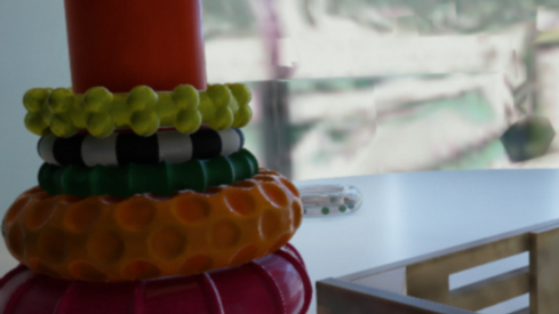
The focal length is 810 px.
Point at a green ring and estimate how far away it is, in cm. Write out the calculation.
Pixel: (88, 178)
Opposite edges: (38, 183), (258, 168)
Span in pixels = √((258 - 38)² + (183 - 168)²) = 221 px
True span ≈ 6.2 cm
Distance from the camera = focal length × true span / span in pixels = 810 × 6.2 / 221 = 22.7 cm
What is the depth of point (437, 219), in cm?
70.1
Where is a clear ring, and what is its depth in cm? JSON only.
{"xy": [321, 206], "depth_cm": 72.1}
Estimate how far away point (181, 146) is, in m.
0.22
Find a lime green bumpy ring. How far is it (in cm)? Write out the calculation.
Pixel: (102, 118)
Opposite edges: (26, 113), (251, 107)
Span in pixels = √((251 - 26)² + (113 - 107)²) = 225 px
True span ≈ 6.2 cm
Distance from the camera = focal length × true span / span in pixels = 810 × 6.2 / 225 = 22.3 cm
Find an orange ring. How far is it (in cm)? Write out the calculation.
Pixel: (164, 243)
Opposite edges: (3, 239), (302, 216)
Span in pixels = √((302 - 3)² + (239 - 216)²) = 300 px
True span ≈ 8.3 cm
Distance from the camera = focal length × true span / span in pixels = 810 × 8.3 / 300 = 22.4 cm
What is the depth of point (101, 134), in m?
0.21
